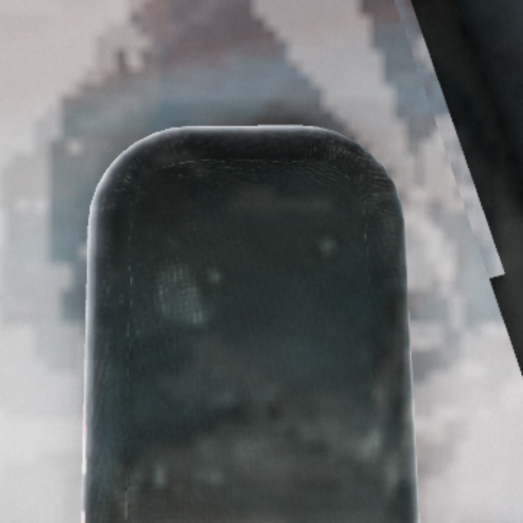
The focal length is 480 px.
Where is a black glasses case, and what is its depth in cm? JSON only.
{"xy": [294, 391], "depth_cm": 8.4}
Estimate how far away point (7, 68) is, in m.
0.128
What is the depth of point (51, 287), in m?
0.122
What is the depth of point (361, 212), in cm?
8.7
